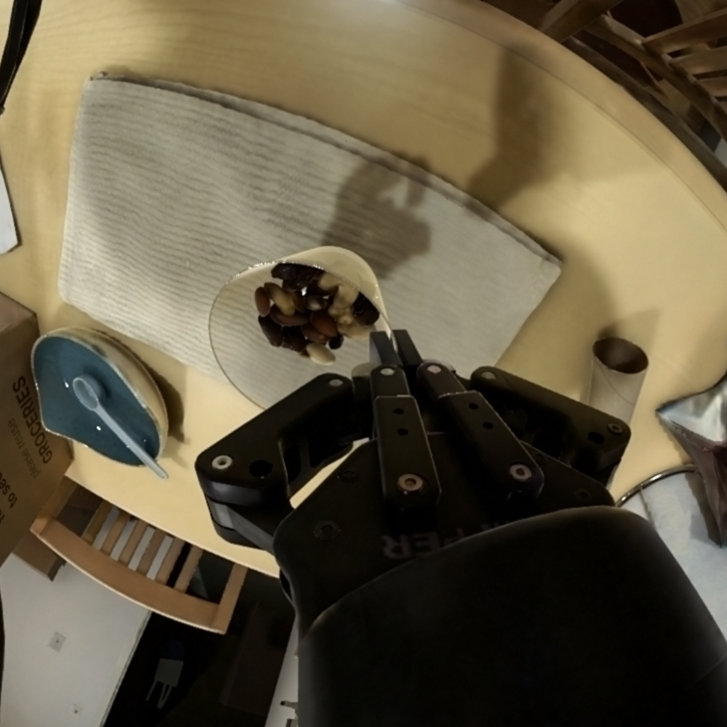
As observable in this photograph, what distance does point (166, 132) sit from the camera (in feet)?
0.639

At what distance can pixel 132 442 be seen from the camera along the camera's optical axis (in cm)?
34.6

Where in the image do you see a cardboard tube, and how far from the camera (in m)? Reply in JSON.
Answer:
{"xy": [608, 381], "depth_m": 0.228}

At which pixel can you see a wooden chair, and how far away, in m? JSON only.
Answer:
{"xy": [574, 13], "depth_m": 0.243}

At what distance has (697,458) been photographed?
285 mm

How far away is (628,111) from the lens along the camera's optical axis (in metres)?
0.160

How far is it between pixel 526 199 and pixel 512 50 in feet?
0.307

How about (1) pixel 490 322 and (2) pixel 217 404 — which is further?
(2) pixel 217 404

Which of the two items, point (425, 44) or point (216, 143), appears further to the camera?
point (216, 143)

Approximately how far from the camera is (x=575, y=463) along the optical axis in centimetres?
9.6

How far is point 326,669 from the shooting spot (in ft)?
0.130

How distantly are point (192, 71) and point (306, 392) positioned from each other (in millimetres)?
224

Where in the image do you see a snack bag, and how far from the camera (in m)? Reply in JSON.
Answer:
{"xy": [715, 416], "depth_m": 0.251}

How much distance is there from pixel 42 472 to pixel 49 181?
40.5 cm

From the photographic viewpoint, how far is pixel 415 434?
0.091 metres

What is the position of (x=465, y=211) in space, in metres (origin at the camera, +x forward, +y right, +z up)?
(0.213, 0.063, 0.091)

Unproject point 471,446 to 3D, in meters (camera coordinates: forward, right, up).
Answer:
(0.090, 0.027, -0.020)

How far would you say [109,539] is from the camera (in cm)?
63.2

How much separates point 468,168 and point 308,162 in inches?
3.80

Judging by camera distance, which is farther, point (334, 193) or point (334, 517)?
point (334, 193)
